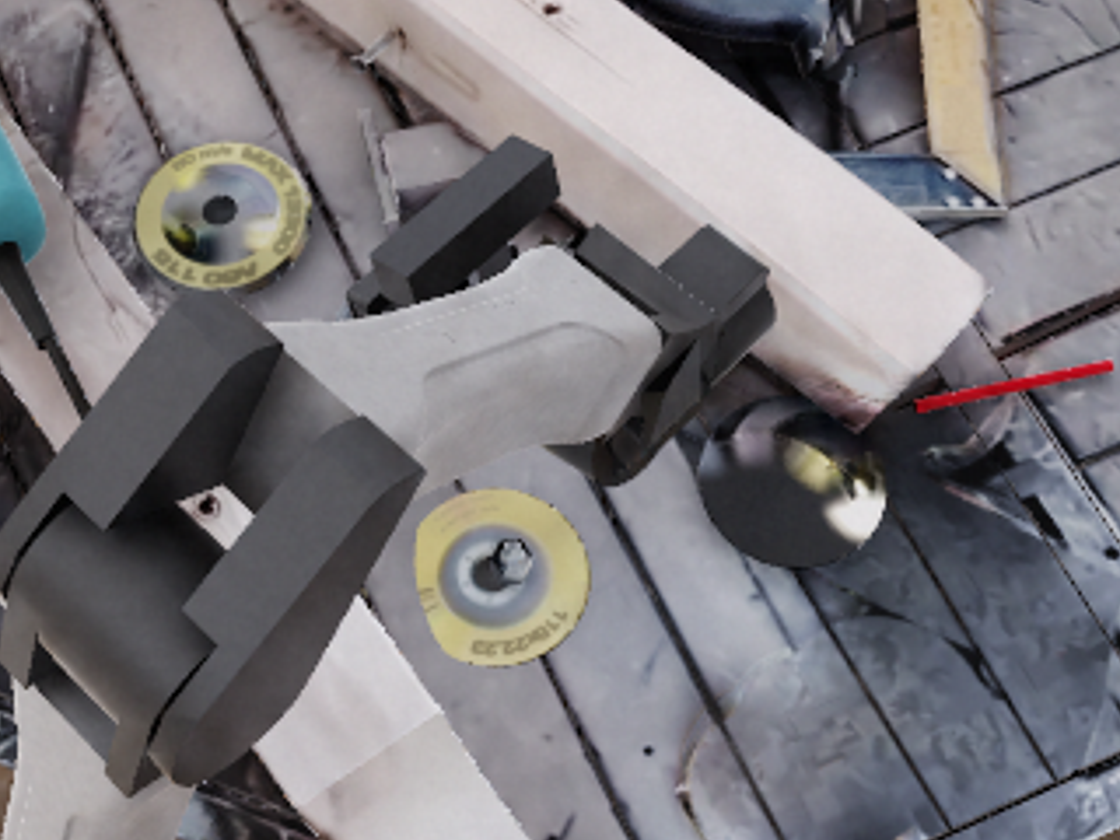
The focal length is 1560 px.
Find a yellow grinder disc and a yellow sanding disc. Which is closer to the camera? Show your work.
Yellow grinder disc: at (208, 260), depth ≈ 92.8 cm
Yellow sanding disc: at (547, 607), depth ≈ 84.4 cm
Depths: 84.4 < 92.8
Answer: yellow sanding disc
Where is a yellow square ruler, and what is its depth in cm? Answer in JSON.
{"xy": [946, 40], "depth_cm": 95.9}
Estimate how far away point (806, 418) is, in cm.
87.7
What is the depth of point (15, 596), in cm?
48.0
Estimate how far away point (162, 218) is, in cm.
94.2
